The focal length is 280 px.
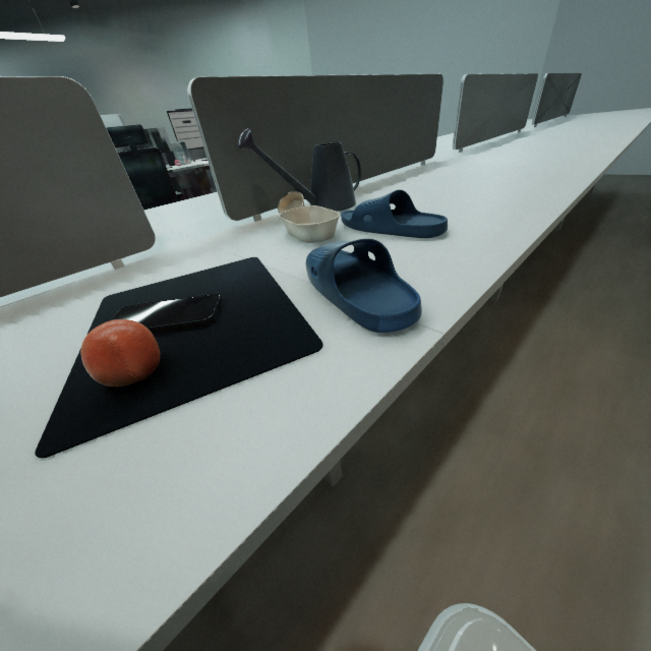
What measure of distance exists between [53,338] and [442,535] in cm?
100.4

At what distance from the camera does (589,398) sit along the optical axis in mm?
1083

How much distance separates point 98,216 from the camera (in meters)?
0.60

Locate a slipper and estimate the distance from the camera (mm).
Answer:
(407,215), 682 mm

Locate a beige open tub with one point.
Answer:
(304, 226)

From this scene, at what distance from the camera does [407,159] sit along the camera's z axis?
1290 millimetres

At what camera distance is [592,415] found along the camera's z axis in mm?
1024

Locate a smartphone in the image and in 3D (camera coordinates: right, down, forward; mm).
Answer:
(162,310), at (-253, -23, 437)

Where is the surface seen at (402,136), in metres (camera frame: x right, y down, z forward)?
(0.330, -0.810, 1.209)

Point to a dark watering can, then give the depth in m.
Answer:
[332,192], 0.831 m

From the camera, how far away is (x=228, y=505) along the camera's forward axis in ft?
0.69

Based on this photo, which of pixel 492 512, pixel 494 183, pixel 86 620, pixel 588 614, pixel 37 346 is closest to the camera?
pixel 86 620

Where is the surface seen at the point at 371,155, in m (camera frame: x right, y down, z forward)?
(0.184, -0.678, 1.120)

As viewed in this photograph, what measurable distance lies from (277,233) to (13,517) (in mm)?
669

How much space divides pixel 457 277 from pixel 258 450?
0.39 m

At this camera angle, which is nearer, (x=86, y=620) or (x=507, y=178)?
(x=86, y=620)

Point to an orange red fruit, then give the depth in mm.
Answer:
(104, 348), 286 mm

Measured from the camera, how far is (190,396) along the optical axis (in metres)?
0.30

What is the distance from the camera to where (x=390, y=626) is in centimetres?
65.9

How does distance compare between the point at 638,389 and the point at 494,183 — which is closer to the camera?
the point at 494,183

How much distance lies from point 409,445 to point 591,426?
63.9 cm

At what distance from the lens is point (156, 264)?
2.147ft
